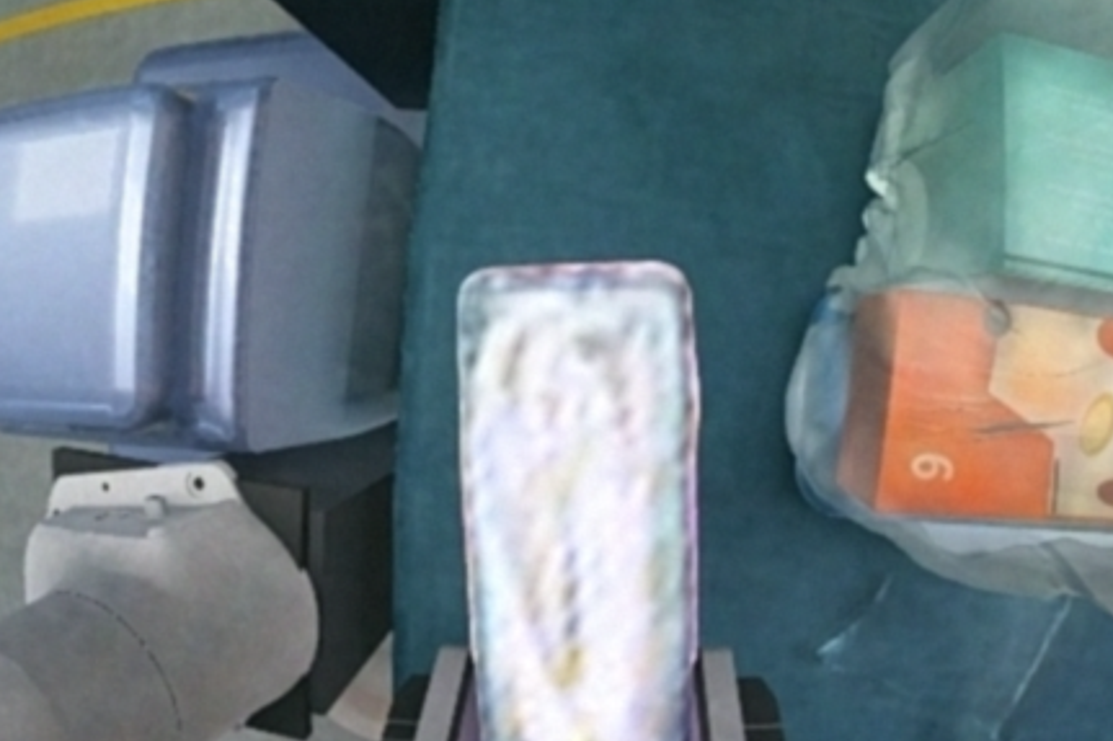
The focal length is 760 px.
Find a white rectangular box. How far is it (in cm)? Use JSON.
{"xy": [602, 664], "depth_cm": 11.6}
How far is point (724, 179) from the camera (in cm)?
39.0
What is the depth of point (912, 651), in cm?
43.7
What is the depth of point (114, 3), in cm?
102.7
